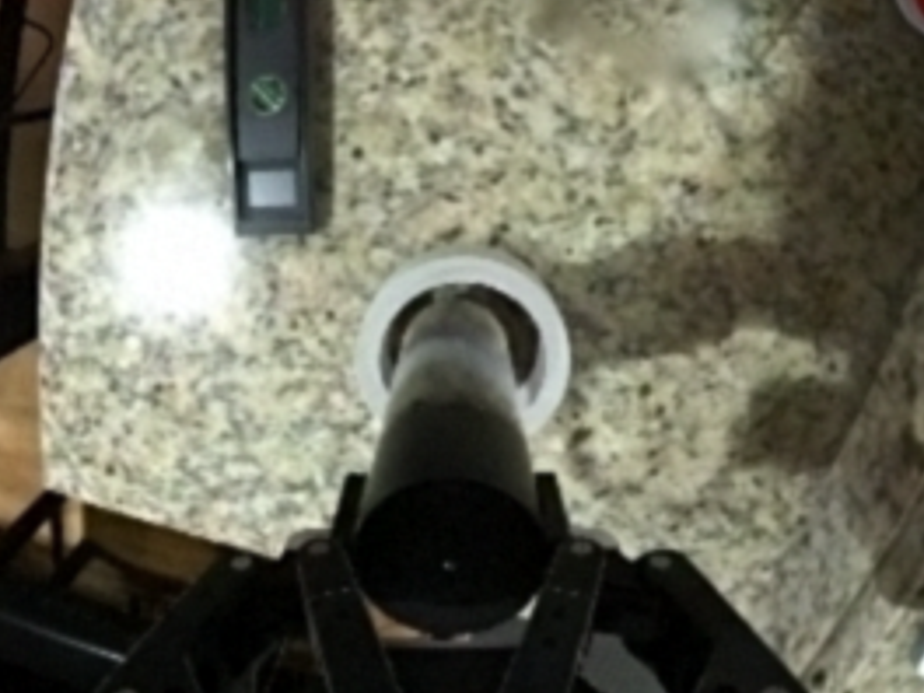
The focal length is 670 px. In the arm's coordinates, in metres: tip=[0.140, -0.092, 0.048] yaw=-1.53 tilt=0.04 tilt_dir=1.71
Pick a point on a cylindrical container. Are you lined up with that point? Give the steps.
Cylindrical container: pixel (463, 355)
Spot straight below the gripper: (462, 356)
Gap right in the picture ≈ 0.002 m
Gap up in the picture ≈ 0.027 m
Picture right, in the arm's axes = (cos(yaw), sin(yaw)) = (cos(-1.53), sin(-1.53)) = (0.041, -0.999)
Picture up, in the arm's axes = (-sin(yaw), cos(yaw)) = (0.999, 0.041)
Move = gap right × picture right + gap up × picture up = 0.002 × (0.041, -0.999) + 0.027 × (0.999, 0.041) = (0.027, -0.001) m
New position = tip + move = (0.140, -0.092) + (0.027, -0.001) = (0.167, -0.093) m
Length of the move = √(0.027² + (-0.001)²) = 0.027 m
Lined up (within 0.02 m)? 0.027 ≥ 0.02, so no
